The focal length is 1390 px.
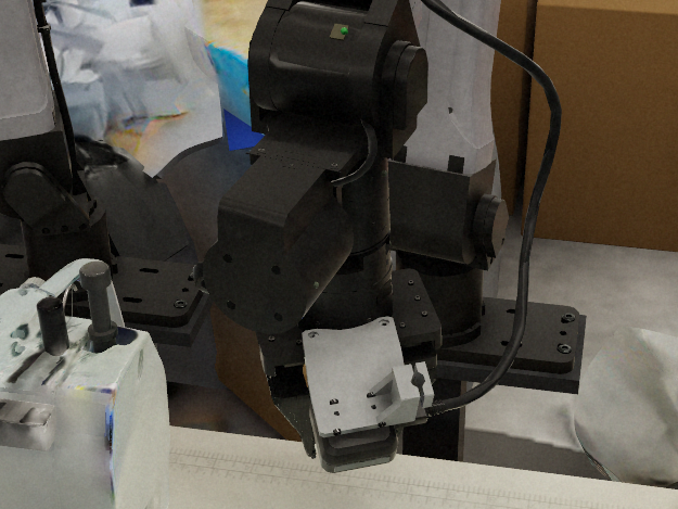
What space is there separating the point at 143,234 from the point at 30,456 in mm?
978

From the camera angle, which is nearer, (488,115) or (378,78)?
(378,78)

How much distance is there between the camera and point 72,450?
636mm

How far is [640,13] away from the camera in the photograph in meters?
2.301

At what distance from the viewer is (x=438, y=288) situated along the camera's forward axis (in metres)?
0.958

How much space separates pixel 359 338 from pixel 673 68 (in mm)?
1710

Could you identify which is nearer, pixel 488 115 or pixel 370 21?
pixel 370 21

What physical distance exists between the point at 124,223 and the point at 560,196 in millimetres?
1143

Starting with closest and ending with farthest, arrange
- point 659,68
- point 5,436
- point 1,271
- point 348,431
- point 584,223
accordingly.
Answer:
point 5,436 → point 348,431 → point 1,271 → point 659,68 → point 584,223

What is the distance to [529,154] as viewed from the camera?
248.3cm

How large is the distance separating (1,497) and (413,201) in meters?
0.358

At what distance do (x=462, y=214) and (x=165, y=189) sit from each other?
4.154 ft

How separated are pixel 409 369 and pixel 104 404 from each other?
16.8 centimetres

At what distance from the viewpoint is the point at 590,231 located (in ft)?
8.338

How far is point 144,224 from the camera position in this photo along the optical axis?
1.616 m

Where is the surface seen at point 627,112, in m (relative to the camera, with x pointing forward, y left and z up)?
(2.400, -0.497, 0.245)

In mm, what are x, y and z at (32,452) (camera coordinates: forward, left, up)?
(640, 141, -91)

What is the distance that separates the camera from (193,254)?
2.112m

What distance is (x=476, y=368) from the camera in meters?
0.977

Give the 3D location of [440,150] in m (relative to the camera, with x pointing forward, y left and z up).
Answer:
(0.896, -0.066, 0.067)

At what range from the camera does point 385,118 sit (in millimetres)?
695

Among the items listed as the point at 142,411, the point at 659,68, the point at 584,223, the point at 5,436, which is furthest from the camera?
the point at 584,223

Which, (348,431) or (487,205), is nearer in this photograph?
(348,431)
